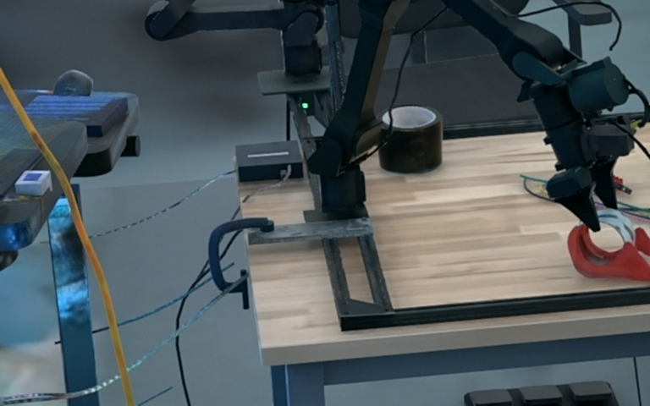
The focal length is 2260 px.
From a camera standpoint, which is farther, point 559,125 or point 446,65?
point 446,65

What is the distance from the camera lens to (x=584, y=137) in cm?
314.3

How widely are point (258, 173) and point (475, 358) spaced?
2.131 feet

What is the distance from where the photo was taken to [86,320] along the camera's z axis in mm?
3482

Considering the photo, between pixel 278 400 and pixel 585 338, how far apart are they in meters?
0.836

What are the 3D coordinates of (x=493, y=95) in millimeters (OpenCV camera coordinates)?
(355, -227, 4755)

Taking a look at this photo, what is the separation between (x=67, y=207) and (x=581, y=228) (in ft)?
2.494

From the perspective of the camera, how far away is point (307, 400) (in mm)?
3142

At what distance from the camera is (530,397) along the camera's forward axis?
449.7 cm

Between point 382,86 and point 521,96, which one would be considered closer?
point 521,96

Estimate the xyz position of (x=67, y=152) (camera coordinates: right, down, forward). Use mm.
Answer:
(-375, -73, 3295)

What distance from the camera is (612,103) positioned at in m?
3.096

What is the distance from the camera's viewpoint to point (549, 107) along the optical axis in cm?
314.4

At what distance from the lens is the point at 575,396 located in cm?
449.5

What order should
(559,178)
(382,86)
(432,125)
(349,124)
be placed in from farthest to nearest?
(382,86)
(432,125)
(349,124)
(559,178)

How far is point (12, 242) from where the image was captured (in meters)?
3.059

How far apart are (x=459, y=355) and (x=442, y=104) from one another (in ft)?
5.322
